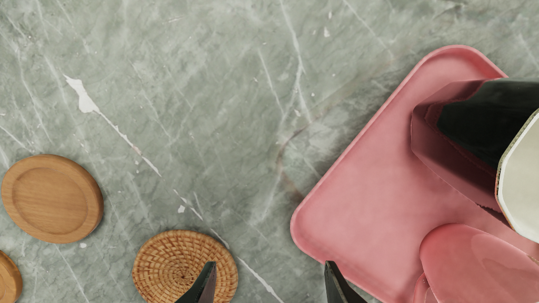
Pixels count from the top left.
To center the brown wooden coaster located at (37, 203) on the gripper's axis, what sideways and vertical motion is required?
Left by 22.0 centimetres / up by 1.8 centimetres.
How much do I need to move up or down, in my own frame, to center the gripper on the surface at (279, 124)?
Up by 9.3 centimetres.
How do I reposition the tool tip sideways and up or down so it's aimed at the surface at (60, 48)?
Left by 17.3 centimetres / up by 15.7 centimetres.
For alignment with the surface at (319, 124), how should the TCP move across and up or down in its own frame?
Right by 4.4 centimetres / up by 9.4 centimetres.
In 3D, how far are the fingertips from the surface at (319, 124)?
13.6 centimetres.
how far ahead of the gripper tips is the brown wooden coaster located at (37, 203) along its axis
9.6 centimetres.
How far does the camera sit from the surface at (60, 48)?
22.7 centimetres.
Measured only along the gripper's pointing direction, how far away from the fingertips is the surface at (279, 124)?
8.8 centimetres.
